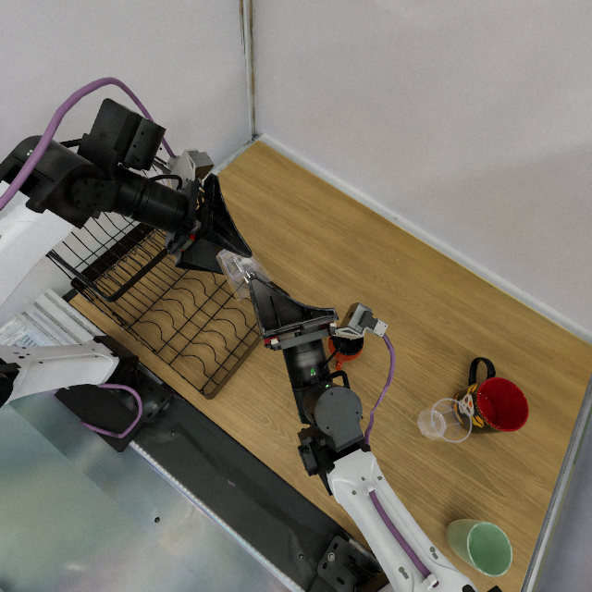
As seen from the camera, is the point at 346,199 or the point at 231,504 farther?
the point at 346,199

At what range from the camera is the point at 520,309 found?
92.5 cm

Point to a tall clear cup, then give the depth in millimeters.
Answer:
(450,424), 760 millimeters

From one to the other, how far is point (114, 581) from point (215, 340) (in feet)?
1.52

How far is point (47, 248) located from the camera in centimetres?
36.6

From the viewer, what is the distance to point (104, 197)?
1.247 ft

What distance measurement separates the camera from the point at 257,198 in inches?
39.39

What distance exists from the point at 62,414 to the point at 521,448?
0.98m

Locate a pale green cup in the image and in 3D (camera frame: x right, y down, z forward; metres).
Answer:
(496, 556), at (0.355, 0.462, 0.625)

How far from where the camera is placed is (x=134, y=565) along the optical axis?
0.63 m

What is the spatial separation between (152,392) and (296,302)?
44.2 centimetres

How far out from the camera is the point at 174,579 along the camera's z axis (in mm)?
628

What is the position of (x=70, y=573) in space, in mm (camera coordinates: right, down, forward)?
(-396, 487, 620)

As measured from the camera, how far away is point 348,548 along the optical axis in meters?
0.64

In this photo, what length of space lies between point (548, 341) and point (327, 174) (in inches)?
29.57

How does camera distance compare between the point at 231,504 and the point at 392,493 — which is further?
the point at 231,504

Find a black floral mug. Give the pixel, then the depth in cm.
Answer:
(500, 411), 77.4 cm

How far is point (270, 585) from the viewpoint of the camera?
636 millimetres

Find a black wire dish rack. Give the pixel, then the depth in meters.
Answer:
(119, 248), 0.838 meters

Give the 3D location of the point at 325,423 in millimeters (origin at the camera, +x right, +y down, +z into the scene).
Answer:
(32, 141, 391)

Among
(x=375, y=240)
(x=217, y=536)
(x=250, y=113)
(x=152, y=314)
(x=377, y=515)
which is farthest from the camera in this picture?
(x=250, y=113)
